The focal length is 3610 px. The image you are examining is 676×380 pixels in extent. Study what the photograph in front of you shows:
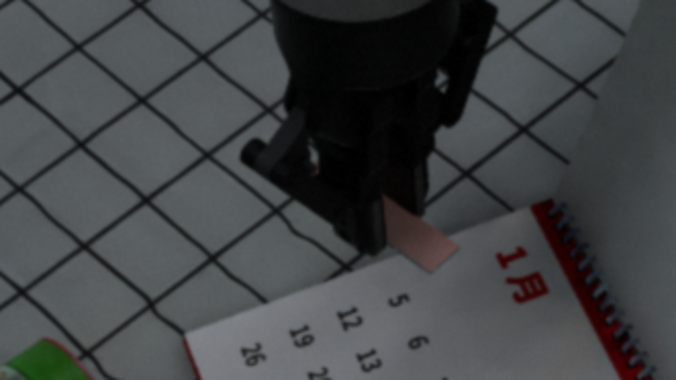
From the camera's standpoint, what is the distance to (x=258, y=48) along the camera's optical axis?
1.72m

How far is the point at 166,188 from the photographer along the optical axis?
166.8 cm

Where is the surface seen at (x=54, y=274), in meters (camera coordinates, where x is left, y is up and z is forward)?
(0.128, -0.038, 1.639)

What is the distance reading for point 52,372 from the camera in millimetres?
1524

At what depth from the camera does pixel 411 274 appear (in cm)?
162.2

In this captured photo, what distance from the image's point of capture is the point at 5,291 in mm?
1635

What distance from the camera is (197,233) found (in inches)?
64.98

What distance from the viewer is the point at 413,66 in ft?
4.67

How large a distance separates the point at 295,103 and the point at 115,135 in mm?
251

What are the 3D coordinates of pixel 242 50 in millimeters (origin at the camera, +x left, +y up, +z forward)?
(46, 66, 1718)

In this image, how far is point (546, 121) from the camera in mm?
1683

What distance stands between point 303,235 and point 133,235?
0.253 feet

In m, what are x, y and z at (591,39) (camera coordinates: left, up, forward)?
(-0.120, 0.071, 1.713)

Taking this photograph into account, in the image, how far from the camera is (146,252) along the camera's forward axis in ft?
5.40
